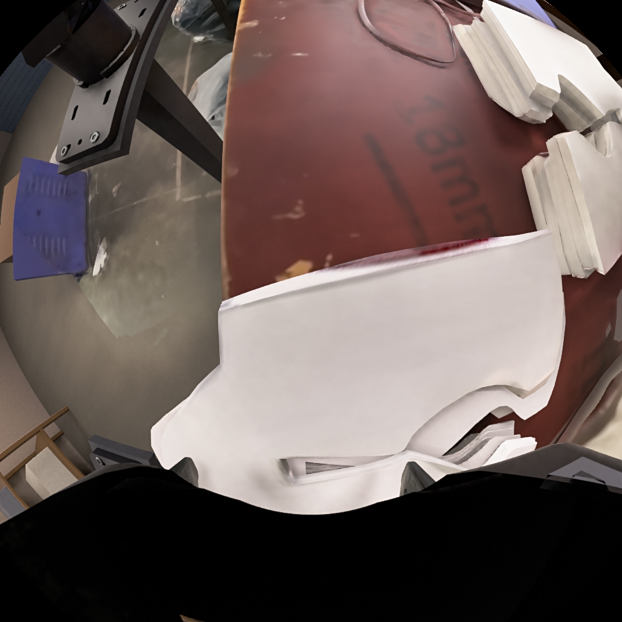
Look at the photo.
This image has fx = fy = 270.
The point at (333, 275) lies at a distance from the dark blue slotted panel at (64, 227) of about 1611 mm.
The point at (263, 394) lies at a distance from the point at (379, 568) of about 117 mm.
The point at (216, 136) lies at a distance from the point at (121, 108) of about 257 mm.
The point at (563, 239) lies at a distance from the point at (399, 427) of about 184 mm.
